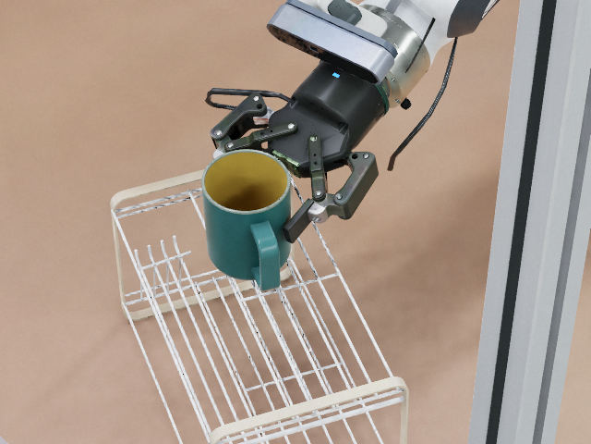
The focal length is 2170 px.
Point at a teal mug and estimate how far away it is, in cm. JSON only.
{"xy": [240, 247], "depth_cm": 189.4}
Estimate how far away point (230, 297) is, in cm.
213.4
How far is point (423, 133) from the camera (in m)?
2.294
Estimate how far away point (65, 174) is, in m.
2.261
